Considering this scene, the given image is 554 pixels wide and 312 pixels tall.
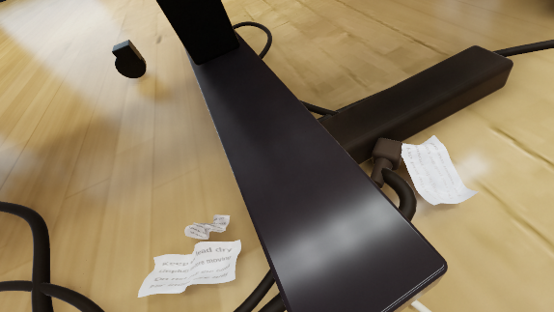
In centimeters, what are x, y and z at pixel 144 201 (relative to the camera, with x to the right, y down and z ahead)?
(-14.4, 5.0, 30.5)

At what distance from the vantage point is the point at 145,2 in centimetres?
98.4

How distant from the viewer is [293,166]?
0.15m

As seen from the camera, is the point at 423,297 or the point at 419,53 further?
the point at 419,53

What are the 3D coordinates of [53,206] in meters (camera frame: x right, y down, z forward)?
(-0.271, 0.061, 0.353)

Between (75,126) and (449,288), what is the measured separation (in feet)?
1.90

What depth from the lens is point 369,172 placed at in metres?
0.23

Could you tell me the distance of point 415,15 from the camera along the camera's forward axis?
0.37 metres

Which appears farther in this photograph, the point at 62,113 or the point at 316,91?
the point at 62,113

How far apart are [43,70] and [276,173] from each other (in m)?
0.90

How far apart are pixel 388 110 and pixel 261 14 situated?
0.47m

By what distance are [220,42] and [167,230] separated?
19.7 centimetres

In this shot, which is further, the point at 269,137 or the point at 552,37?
the point at 552,37

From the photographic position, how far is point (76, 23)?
106.0 cm

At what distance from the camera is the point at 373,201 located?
0.390 ft

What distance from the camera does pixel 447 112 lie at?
223mm

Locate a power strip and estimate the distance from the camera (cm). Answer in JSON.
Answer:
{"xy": [377, 121], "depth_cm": 21.8}

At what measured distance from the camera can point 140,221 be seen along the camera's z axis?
288 mm
